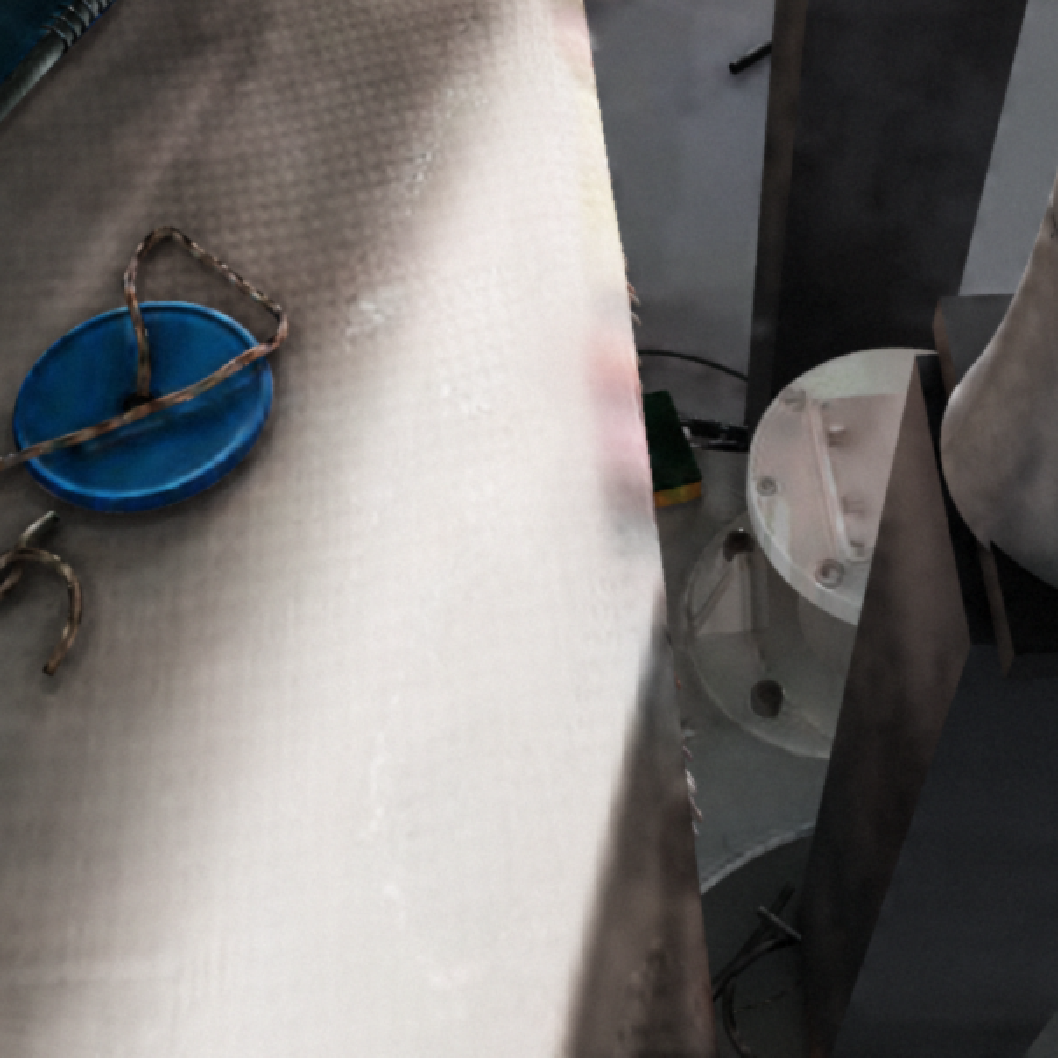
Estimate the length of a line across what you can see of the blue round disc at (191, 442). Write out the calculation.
Actual span ≈ 9.0 cm
Endpoints: (61, 499), (271, 407)
Apparent span = √((271 − 61)² + (499 − 407)²) = 229 px
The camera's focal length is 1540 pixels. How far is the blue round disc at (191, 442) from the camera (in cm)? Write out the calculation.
Distance = focal length × actual span / apparent span = 1540 × 9.0 / 229 = 60.5 cm
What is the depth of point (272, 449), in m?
0.64
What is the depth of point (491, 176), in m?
0.73
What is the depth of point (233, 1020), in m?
0.50
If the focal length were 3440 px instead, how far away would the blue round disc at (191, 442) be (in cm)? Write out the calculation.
Distance = focal length × actual span / apparent span = 3440 × 9.0 / 229 = 135.2 cm
